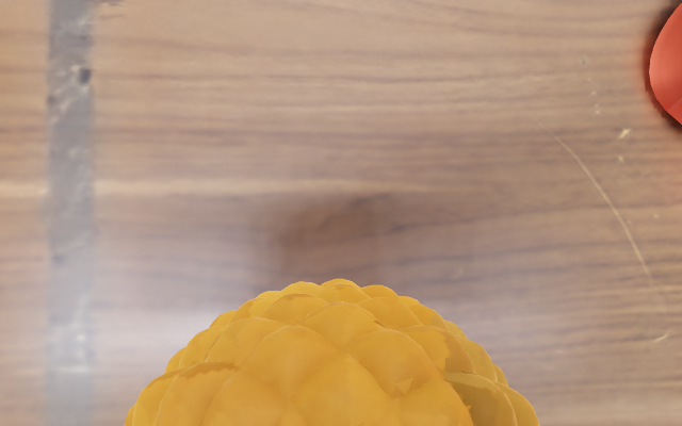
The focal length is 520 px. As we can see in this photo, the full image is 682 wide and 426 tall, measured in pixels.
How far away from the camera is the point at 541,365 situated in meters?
0.233

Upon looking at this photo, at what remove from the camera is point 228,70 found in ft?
0.751

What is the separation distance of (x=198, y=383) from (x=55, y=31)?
0.209 meters

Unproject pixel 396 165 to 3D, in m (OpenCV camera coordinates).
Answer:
(0.025, -0.021, 0.232)

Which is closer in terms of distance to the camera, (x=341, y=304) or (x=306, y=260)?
(x=341, y=304)

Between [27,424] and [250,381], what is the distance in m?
0.203

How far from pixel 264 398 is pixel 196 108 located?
0.592 feet

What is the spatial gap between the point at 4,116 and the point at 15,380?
0.114 metres

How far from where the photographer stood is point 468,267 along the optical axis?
0.232m

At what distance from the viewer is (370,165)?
0.758 feet

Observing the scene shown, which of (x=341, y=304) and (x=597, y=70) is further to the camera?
(x=597, y=70)

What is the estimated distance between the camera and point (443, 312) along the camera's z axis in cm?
23.1

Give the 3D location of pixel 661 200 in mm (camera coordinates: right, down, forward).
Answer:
(147, -6, 237)

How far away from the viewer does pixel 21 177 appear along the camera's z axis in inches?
8.81

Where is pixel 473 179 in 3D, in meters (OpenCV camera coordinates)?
(0.060, -0.015, 0.233)

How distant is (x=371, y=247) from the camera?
23.0 cm

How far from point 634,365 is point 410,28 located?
0.602ft

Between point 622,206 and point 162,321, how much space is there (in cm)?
21.3

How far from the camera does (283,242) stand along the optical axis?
229mm

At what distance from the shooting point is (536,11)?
0.774 feet
